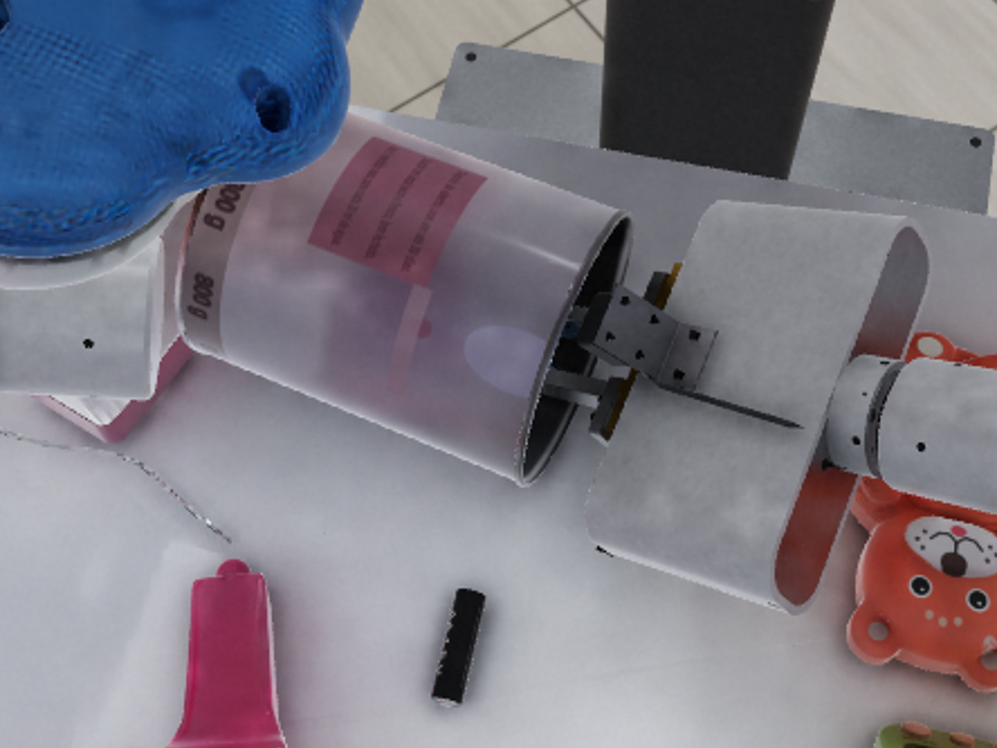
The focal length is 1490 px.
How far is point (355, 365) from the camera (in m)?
0.620
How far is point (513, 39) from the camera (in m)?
1.964
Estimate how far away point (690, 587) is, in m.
0.666
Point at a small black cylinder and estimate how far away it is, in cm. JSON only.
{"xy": [463, 650], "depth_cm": 64.5}
